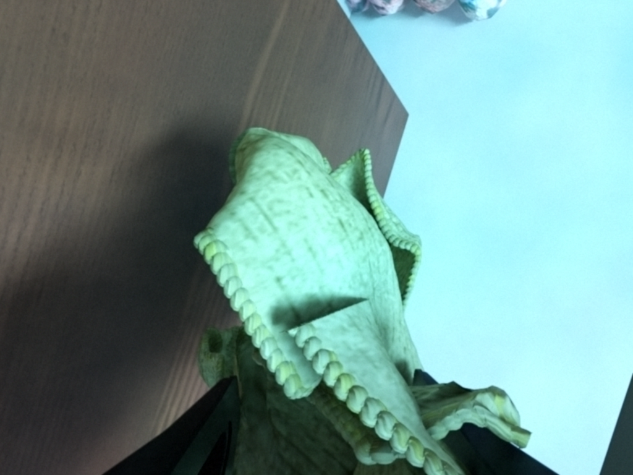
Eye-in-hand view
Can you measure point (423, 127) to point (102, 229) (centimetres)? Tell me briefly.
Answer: Just about 47.9 cm.
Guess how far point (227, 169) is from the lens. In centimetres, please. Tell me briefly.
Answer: That's 28.8 cm.
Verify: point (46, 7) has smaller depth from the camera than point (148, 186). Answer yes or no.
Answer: yes
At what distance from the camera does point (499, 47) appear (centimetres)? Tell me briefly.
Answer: Its depth is about 54.7 cm.
